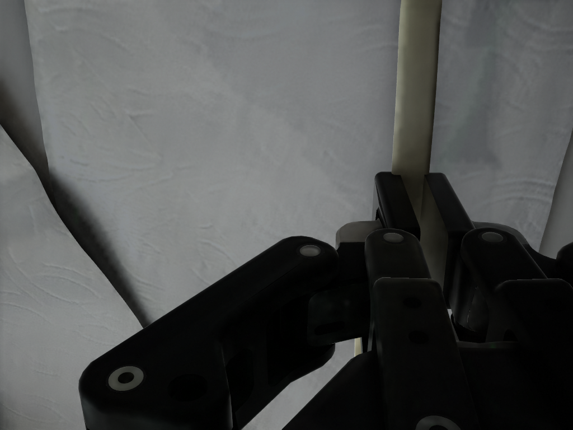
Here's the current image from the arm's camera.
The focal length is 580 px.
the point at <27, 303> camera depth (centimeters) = 23
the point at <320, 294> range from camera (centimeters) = 12
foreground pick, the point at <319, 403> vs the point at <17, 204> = point at <319, 403>
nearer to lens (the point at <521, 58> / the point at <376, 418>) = point at <376, 418>
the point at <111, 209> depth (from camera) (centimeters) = 22
